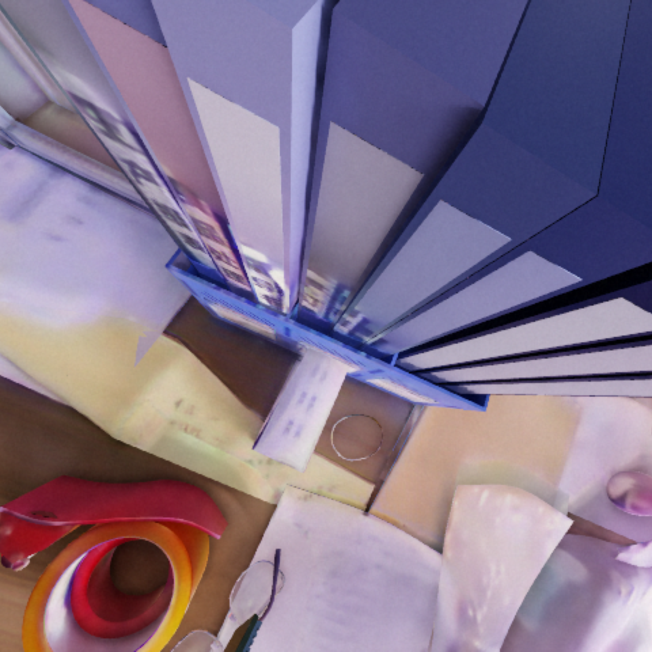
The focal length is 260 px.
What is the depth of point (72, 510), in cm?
22.2
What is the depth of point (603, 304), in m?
0.08
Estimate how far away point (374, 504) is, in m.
0.32
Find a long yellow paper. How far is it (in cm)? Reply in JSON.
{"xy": [90, 348], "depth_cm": 28.5}
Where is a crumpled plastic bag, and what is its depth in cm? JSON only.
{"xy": [504, 519], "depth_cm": 32.6}
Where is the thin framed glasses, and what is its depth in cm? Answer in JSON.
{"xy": [261, 573], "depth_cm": 27.7}
